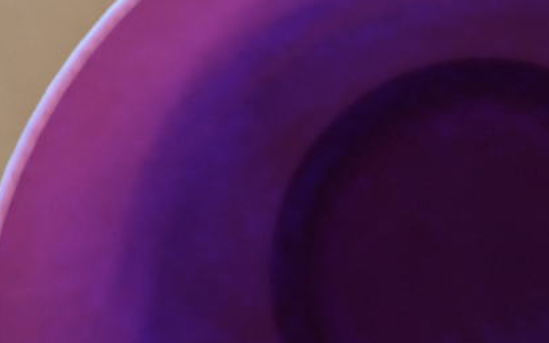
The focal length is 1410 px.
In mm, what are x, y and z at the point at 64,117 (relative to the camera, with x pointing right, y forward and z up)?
(-16, 111, 4)

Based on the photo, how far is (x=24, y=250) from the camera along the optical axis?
0.373ft

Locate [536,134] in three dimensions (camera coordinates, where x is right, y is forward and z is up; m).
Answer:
(0.034, 0.183, 0.005)

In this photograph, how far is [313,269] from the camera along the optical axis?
189 mm

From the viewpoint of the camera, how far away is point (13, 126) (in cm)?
19.4

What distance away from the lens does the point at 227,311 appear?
167mm

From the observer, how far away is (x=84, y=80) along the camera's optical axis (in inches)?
4.33

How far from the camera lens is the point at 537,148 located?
18.3 centimetres

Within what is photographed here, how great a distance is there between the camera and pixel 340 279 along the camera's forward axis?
7.37 inches

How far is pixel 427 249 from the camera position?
0.186 m

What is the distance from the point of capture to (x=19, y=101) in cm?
19.4
